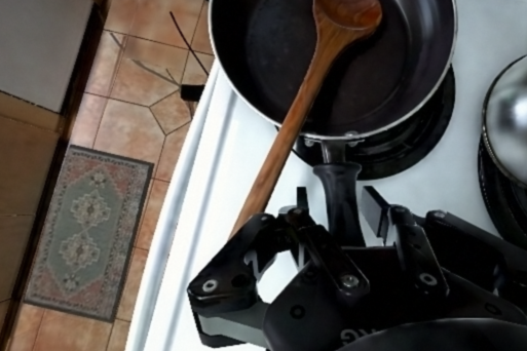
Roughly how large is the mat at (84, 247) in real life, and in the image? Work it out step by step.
True size ≈ 81.7 cm
Endpoints: (67, 313), (109, 152)
Size in pixels = √((109 - 67)² + (313 - 152)²) = 166 px
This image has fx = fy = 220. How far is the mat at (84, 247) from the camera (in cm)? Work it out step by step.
Depth = focal length · true size / size in pixels = 220 · 81.7 / 166 = 108.3 cm
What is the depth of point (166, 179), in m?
1.124
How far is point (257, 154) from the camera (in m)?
0.225
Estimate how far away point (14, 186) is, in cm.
96.3
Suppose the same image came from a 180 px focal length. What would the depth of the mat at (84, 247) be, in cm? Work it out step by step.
Depth = focal length · true size / size in pixels = 180 · 81.7 / 166 = 88.6 cm
